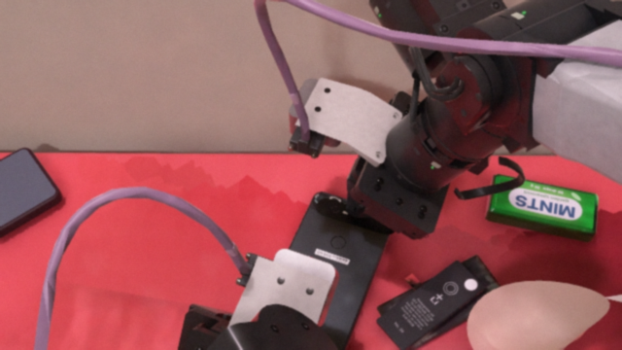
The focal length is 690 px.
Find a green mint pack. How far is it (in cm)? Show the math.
Pixel: (515, 207)
Opposite edges: (538, 232), (548, 183)
Apparent size = sqrt((548 - 538)**2 + (232 - 183)**2) = 50 px
Real size ~ 4.4 cm
Distance = focal length * real size / apparent size = 690 * 4.4 / 50 = 60.7 cm
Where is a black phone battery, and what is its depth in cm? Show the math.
Pixel: (399, 320)
Opposite edges: (408, 276), (443, 321)
Apparent size = sqrt((443 - 408)**2 + (321 - 276)**2) = 57 px
Real size ~ 4.7 cm
Distance = focal length * real size / apparent size = 690 * 4.7 / 57 = 56.9 cm
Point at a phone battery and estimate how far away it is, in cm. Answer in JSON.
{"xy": [489, 279], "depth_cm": 57.3}
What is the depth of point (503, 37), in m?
0.346
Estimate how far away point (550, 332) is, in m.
0.504
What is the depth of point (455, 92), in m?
0.368
